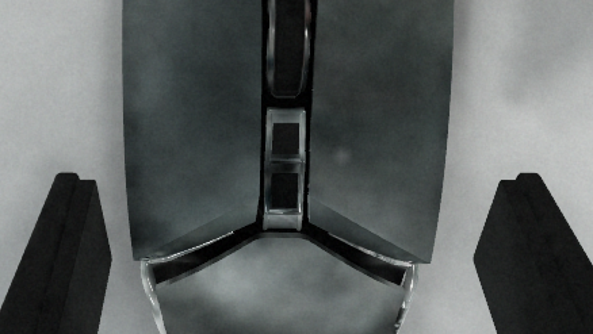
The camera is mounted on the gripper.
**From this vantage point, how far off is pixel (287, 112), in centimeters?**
Pixel (287, 112) appears at a camera distance of 12.0cm.

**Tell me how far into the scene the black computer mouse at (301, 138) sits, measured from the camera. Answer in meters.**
The black computer mouse at (301, 138) is at a depth of 0.122m.

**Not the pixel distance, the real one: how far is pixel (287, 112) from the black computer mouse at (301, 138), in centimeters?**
The distance separating pixel (287, 112) and the black computer mouse at (301, 138) is roughly 0.5cm.

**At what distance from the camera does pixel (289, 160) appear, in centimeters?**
Measured from the camera, pixel (289, 160) is 12.3cm away.

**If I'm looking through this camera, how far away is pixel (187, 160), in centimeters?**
From the viewpoint of this photo, pixel (187, 160) is 12.5cm away.

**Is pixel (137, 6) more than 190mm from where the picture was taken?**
Nope

